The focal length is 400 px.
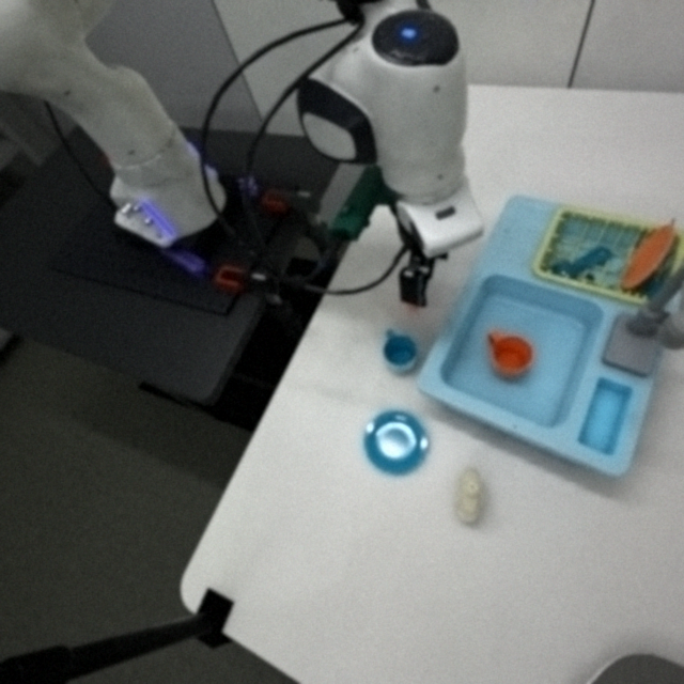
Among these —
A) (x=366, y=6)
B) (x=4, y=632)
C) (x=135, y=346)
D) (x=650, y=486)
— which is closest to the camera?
(x=366, y=6)

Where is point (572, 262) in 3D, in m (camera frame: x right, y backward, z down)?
(0.379, -0.663, -0.131)

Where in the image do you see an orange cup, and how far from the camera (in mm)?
(511,356), 617 mm

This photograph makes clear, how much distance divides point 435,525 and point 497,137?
80.7 cm

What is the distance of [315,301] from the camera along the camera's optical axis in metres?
1.024

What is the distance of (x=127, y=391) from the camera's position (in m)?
1.581

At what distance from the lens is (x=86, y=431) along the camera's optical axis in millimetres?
1538

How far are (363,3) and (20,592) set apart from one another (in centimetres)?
181.0

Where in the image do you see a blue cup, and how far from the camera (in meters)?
(402, 361), 0.689 meters

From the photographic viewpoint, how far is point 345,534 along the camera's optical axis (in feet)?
1.929

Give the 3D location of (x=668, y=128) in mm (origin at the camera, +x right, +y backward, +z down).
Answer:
(649, -801, -424)

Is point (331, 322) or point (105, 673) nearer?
point (331, 322)

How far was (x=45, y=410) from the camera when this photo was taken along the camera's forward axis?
5.324 ft

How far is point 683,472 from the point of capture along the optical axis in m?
0.536

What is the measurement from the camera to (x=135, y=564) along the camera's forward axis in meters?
1.271

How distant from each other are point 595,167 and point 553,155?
8.5 cm

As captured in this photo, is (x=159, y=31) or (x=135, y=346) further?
(x=159, y=31)

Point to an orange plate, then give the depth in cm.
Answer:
(656, 250), 56.6 cm

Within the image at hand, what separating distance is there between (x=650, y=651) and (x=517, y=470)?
0.231m

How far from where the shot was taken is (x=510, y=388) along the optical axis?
0.598 m

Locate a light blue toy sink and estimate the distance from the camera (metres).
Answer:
(600,394), 0.546 metres

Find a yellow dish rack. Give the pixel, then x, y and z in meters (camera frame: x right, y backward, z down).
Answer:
(648, 226), at (0.463, -0.609, -0.175)

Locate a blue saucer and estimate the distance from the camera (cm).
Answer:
(395, 446), 62.7 cm
